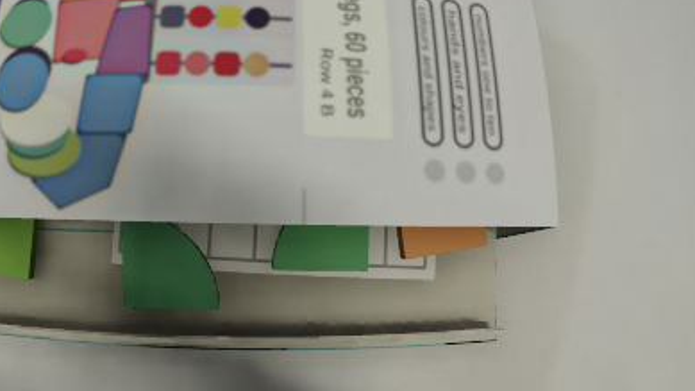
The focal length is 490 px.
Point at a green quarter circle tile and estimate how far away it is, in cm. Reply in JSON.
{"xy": [152, 268], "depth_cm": 12.2}
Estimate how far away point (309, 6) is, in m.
0.110
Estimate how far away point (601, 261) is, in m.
0.145
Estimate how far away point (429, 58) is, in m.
0.111
